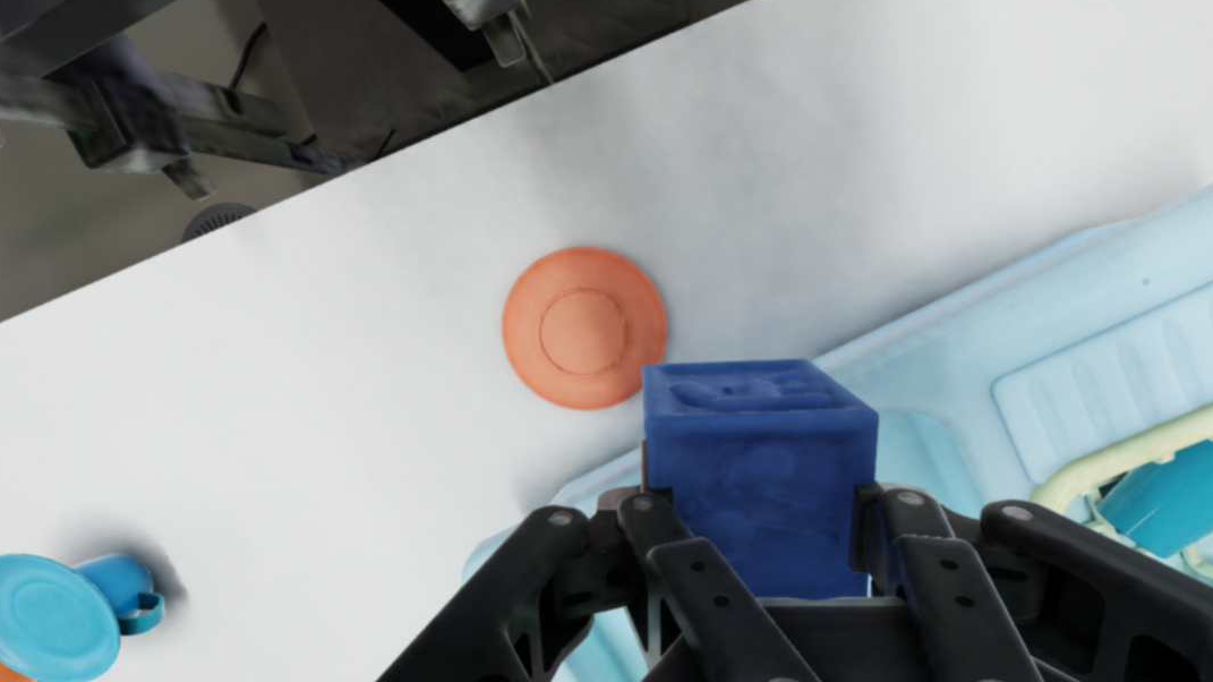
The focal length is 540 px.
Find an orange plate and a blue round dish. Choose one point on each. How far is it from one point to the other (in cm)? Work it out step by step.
Orange plate: at (586, 346), depth ≈ 31.1 cm
Blue round dish: at (23, 605), depth ≈ 34.0 cm
Gap across the image ≈ 39.1 cm
Depth gap = 34.0 − 31.1 = 2.9 cm
Distance = √(gap across the image² + depth gap²) = √(39.1² + 2.9²) = 39.2 cm
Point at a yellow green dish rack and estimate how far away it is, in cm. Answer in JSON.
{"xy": [1128, 458], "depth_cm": 20.2}
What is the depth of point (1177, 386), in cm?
20.1
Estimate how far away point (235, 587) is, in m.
0.380
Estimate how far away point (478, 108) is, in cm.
72.8
